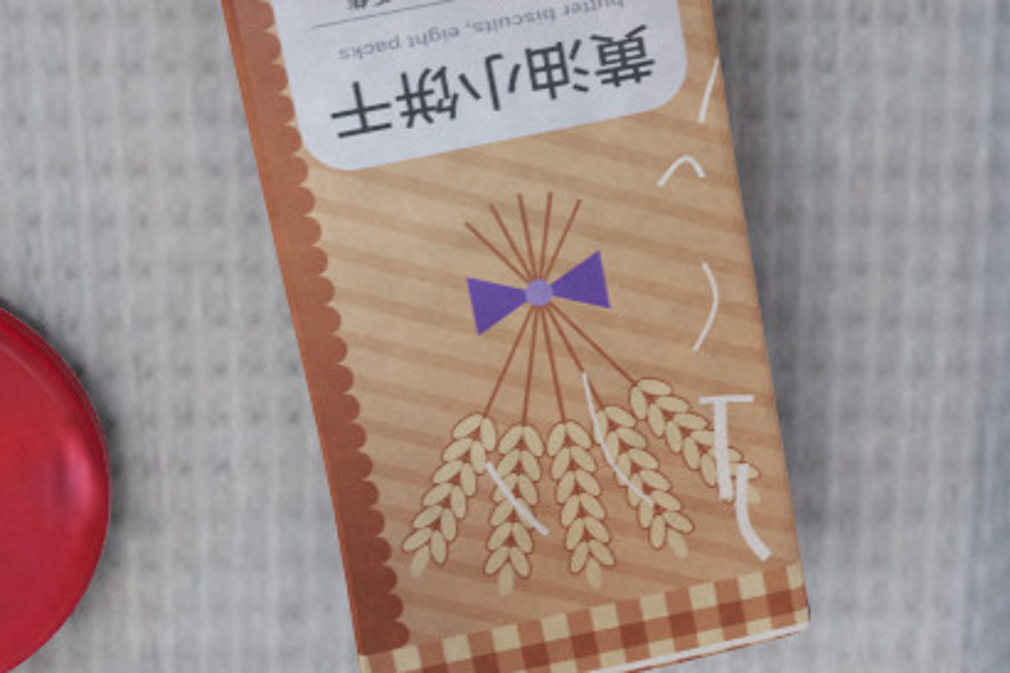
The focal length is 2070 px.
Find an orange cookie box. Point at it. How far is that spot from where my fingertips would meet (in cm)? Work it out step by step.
Where the fingertips would meet: pixel (523, 593), depth ~ 15.3 cm
Orange cookie box: pixel (407, 166), depth ~ 39.1 cm
Ahead = object depth - fingertip depth = 39.1 - 15.3 = 23.8 cm
Right of the fingertips ~ -2.9 cm
Down from the fingertips ~ -2.2 cm
Distance = sqrt(ahead**2 + right**2 + down**2) = sqrt(23.8**2 + (-2.9)**2 + (-2.2)**2) = 24.1 cm
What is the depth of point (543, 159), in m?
0.393
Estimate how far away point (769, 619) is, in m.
0.415
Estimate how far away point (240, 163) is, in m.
0.444
